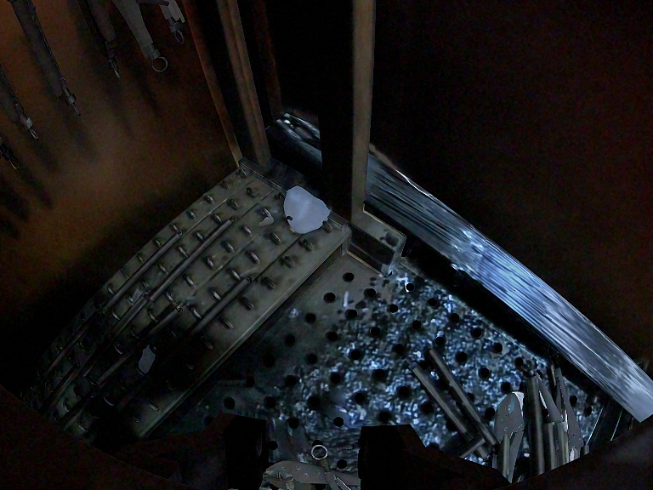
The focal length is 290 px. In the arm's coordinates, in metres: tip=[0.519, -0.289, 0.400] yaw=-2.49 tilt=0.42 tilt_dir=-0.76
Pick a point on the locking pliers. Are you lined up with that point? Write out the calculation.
Locking pliers: pixel (128, 8)
Where the gripper would land: (337, 415)
Error right in the picture ≈ -0.256 m
Error up in the picture ≈ 0.356 m
Picture right, in the arm's axes = (cos(yaw), sin(yaw)) = (cos(-2.49), sin(-2.49)) = (-0.795, -0.606)
Picture up, in the arm's axes = (-sin(yaw), cos(yaw)) = (0.606, -0.795)
Move = error right × picture right + error up × picture up = -0.256 × (-0.795, -0.606) + 0.356 × (0.606, -0.795) = (0.419, -0.128) m
New position = tip + move = (0.519, -0.289) + (0.419, -0.128) = (0.938, -0.417) m
Length of the move = √(0.419² + (-0.128)²) = 0.438 m
Lined up (within 0.02 m)? 0.438 ≥ 0.02, so no
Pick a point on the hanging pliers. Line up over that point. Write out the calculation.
Hanging pliers: pixel (29, 124)
Where the gripper would land: (337, 415)
Error right in the picture ≈ -0.371 m
Error up in the picture ≈ 0.219 m
Picture right, in the arm's axes = (cos(yaw), sin(yaw)) = (cos(-2.49), sin(-2.49)) = (-0.795, -0.606)
Picture up, in the arm's axes = (-sin(yaw), cos(yaw)) = (0.606, -0.795)
Move = error right × picture right + error up × picture up = -0.371 × (-0.795, -0.606) + 0.219 × (0.606, -0.795) = (0.428, 0.051) m
New position = tip + move = (0.519, -0.289) + (0.428, 0.051) = (0.947, -0.238) m
Length of the move = √(0.428² + 0.051²) = 0.431 m
Lined up to begin with (within 0.02 m)? 0.431 ≥ 0.02, so no
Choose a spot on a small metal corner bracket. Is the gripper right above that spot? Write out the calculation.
Small metal corner bracket: pixel (362, 238)
Where the gripper would land: (337, 415)
Error right in the picture ≈ 0.032 m
Error up in the picture ≈ 0.278 m
Picture right, in the arm's axes = (cos(yaw), sin(yaw)) = (cos(-2.49), sin(-2.49)) = (-0.795, -0.606)
Picture up, in the arm's axes = (-sin(yaw), cos(yaw)) = (0.606, -0.795)
Move = error right × picture right + error up × picture up = 0.032 × (-0.795, -0.606) + 0.278 × (0.606, -0.795) = (0.143, -0.240) m
New position = tip + move = (0.519, -0.289) + (0.143, -0.240) = (0.662, -0.529) m
Length of the move = √(0.143² + (-0.240)²) = 0.279 m
Lined up (within 0.02 m)? 0.279 ≥ 0.02, so no
